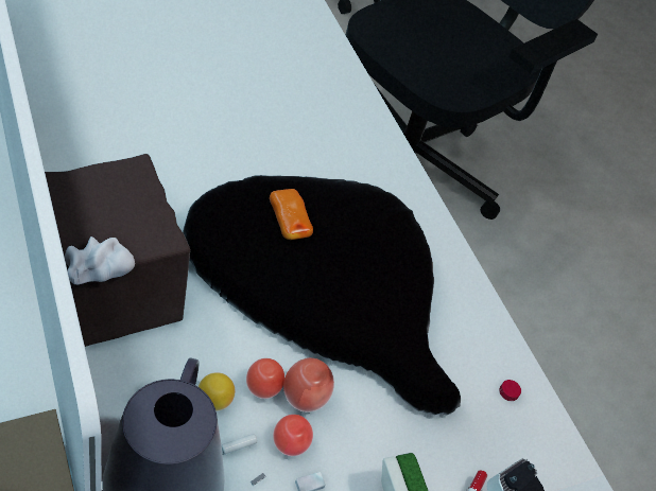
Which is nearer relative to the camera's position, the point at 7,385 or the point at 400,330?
the point at 7,385

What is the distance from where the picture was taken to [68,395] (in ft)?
2.797

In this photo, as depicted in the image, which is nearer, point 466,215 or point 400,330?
point 400,330

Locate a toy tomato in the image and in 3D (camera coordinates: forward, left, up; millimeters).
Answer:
[308, 375], at (1123, 27, -177)

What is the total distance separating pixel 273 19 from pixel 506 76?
765mm

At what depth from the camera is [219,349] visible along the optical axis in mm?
1209

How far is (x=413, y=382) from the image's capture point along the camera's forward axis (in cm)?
117.8

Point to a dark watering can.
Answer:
[152,451]

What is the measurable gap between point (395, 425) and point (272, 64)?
0.800m

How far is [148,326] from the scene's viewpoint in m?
1.195

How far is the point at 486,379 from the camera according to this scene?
4.151 ft

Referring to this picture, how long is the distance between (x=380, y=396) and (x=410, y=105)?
109.7cm

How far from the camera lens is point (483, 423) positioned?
121.5 centimetres

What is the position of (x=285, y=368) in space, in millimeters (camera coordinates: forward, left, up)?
(1210, 63, -180)

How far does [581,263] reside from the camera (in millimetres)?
2502

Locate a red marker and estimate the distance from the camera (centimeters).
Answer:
(481, 477), 112.4 centimeters

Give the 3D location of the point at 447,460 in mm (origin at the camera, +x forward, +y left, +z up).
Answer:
(1166, -168, -302)

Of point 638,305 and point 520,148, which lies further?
point 520,148

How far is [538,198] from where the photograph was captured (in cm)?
264.8

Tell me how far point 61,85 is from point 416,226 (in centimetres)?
69.3
